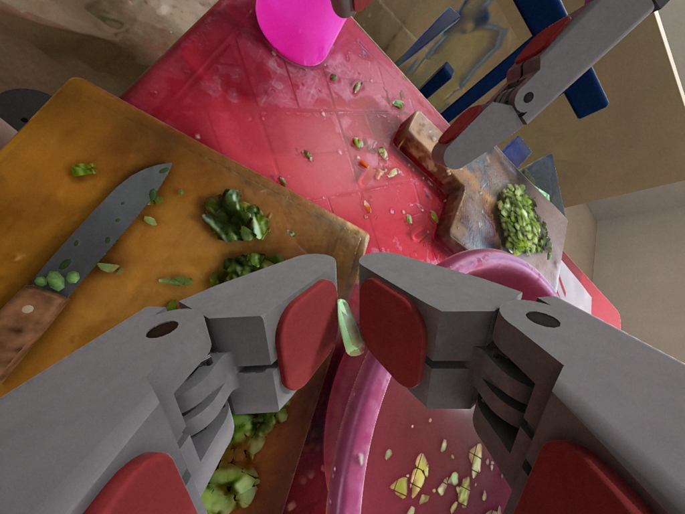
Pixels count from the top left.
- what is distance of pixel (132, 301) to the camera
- 0.156 meters
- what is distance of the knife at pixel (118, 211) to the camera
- 0.153 meters
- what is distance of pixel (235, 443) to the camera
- 0.164 meters
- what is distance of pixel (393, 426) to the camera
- 0.203 meters
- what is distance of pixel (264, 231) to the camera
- 0.197 meters
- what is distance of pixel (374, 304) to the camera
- 0.079 meters
